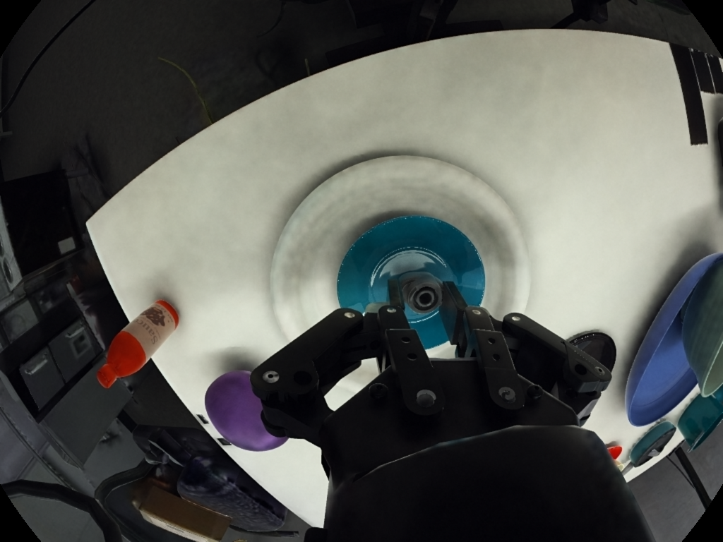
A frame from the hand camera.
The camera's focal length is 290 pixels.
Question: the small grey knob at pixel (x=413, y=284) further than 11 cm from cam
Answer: Yes

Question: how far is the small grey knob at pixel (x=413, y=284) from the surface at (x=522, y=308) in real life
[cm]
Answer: The Euclidean distance from the surface at (x=522, y=308) to the small grey knob at pixel (x=413, y=284) measures 8.6 cm.

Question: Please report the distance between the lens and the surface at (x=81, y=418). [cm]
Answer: The camera is separated from the surface at (x=81, y=418) by 68.5 cm.

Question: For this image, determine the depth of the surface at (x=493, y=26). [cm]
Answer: The camera sees the surface at (x=493, y=26) at a depth of 63.1 cm.

